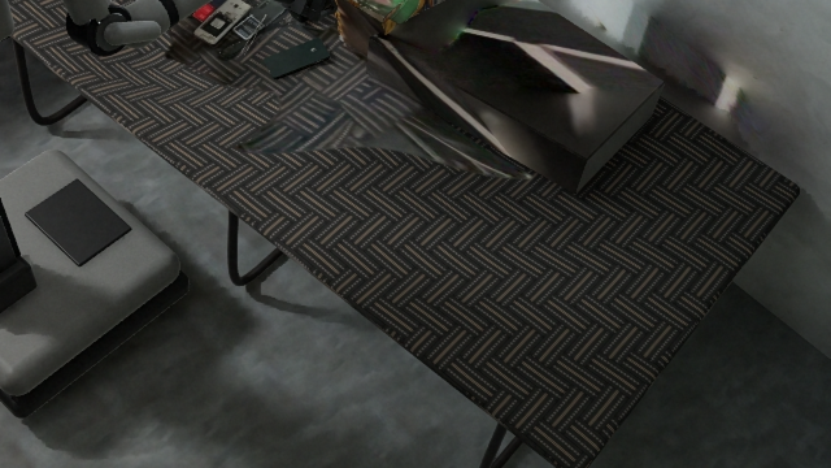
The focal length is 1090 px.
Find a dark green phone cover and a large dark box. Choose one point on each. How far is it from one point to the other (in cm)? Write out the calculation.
Dark green phone cover: pixel (309, 53), depth ≈ 257.7 cm
Large dark box: pixel (477, 76), depth ≈ 239.4 cm
Difference across the image ≈ 39.3 cm
Depth difference = 257.7 - 239.4 = 18.3 cm
Total distance = √(difference across the image² + depth difference²) = √(39.3² + 18.3²) = 43.4 cm
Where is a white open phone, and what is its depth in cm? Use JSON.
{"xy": [223, 18], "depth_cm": 268.2}
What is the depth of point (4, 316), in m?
2.344
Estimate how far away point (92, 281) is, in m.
2.413
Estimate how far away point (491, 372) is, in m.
2.118
